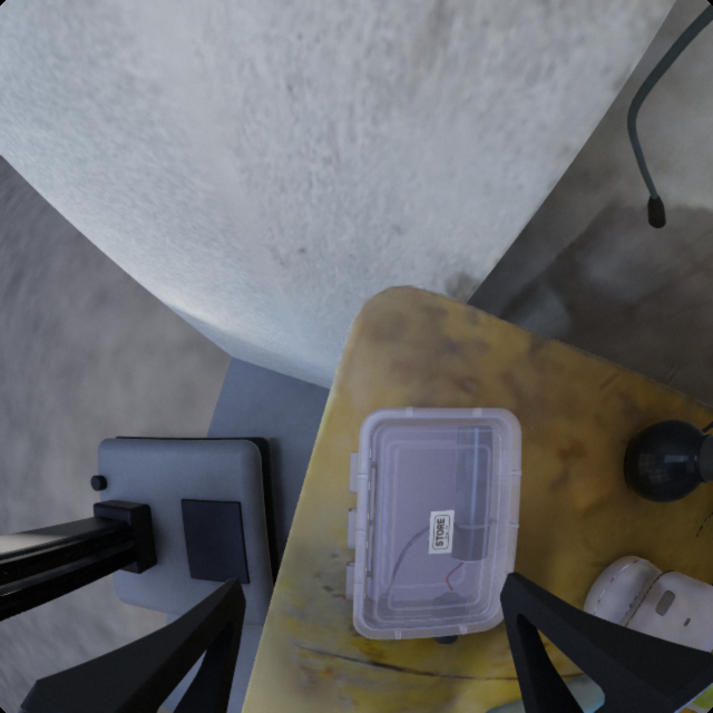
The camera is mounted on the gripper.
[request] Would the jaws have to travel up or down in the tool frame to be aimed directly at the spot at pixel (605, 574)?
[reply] Down
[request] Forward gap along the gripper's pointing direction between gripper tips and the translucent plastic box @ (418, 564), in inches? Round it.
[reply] 1 inch
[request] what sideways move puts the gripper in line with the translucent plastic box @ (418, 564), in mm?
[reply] 19 millimetres right
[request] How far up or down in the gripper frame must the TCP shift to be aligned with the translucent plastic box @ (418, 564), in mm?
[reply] 13 millimetres down
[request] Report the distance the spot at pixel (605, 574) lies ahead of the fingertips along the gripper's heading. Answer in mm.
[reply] 33 millimetres
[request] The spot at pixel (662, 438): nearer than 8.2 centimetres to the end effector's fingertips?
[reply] No
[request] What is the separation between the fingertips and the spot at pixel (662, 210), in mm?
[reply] 209 millimetres
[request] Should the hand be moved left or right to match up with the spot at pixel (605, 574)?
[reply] Right
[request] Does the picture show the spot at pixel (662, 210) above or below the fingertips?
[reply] Above
